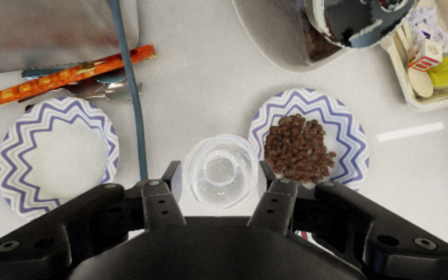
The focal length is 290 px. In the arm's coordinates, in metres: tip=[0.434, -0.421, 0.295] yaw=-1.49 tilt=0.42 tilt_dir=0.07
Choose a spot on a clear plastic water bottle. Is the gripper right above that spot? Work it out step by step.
Clear plastic water bottle: at (221, 188)
Spot straight below the gripper: (221, 187)
Gap right in the picture ≈ 0.001 m
Gap up in the picture ≈ -0.008 m
Picture right, in the arm's axes = (cos(yaw), sin(yaw)) = (cos(-1.49), sin(-1.49)) = (0.081, -0.997)
Picture up, in the arm's axes = (-sin(yaw), cos(yaw)) = (0.997, 0.081)
Move = gap right × picture right + gap up × picture up = 0.001 × (0.081, -0.997) + (-0.008) × (0.997, 0.081) = (-0.008, -0.002) m
Target = tip + move = (0.434, -0.421) + (-0.008, -0.002) = (0.426, -0.423) m
Distance to move = √((-0.008)² + (-0.002)²) = 0.008 m
Lined up (within 0.02 m)? 0.008 < 0.02, so yes
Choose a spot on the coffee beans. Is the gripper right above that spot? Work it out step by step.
Coffee beans: at (286, 143)
Spot straight below the gripper: (221, 187)
Gap right in the picture ≈ 0.086 m
Gap up in the picture ≈ 0.055 m
Picture right, in the arm's axes = (cos(yaw), sin(yaw)) = (cos(-1.49), sin(-1.49)) = (0.081, -0.997)
Picture up, in the arm's axes = (-sin(yaw), cos(yaw)) = (0.997, 0.081)
Move = gap right × picture right + gap up × picture up = 0.086 × (0.081, -0.997) + 0.055 × (0.997, 0.081) = (0.062, -0.081) m
Target = tip + move = (0.434, -0.421) + (0.062, -0.081) = (0.496, -0.502) m
Distance to move = √(0.062² + (-0.081)²) = 0.102 m
Lined up (within 0.02 m)? 0.102 ≥ 0.02, so no
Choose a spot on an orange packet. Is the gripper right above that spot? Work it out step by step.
Orange packet: at (89, 70)
Spot straight below the gripper: (221, 187)
Gap right in the picture ≈ -0.172 m
Gap up in the picture ≈ 0.150 m
Picture right, in the arm's axes = (cos(yaw), sin(yaw)) = (cos(-1.49), sin(-1.49)) = (0.081, -0.997)
Picture up, in the arm's axes = (-sin(yaw), cos(yaw)) = (0.997, 0.081)
Move = gap right × picture right + gap up × picture up = -0.172 × (0.081, -0.997) + 0.150 × (0.997, 0.081) = (0.136, 0.184) m
Target = tip + move = (0.434, -0.421) + (0.136, 0.184) = (0.570, -0.237) m
Distance to move = √(0.136² + 0.184²) = 0.229 m
Lined up (within 0.02 m)? 0.229 ≥ 0.02, so no
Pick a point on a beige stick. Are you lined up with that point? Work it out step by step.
Beige stick: at (409, 38)
Spot straight below the gripper: (221, 187)
Gap right in the picture ≈ 0.266 m
Gap up in the picture ≈ 0.207 m
Picture right, in the arm's axes = (cos(yaw), sin(yaw)) = (cos(-1.49), sin(-1.49)) = (0.081, -0.997)
Picture up, in the arm's axes = (-sin(yaw), cos(yaw)) = (0.997, 0.081)
Move = gap right × picture right + gap up × picture up = 0.266 × (0.081, -0.997) + 0.207 × (0.997, 0.081) = (0.228, -0.248) m
Target = tip + move = (0.434, -0.421) + (0.228, -0.248) = (0.662, -0.669) m
Distance to move = √(0.228² + (-0.248)²) = 0.337 m
Lined up (within 0.02 m)? 0.337 ≥ 0.02, so no
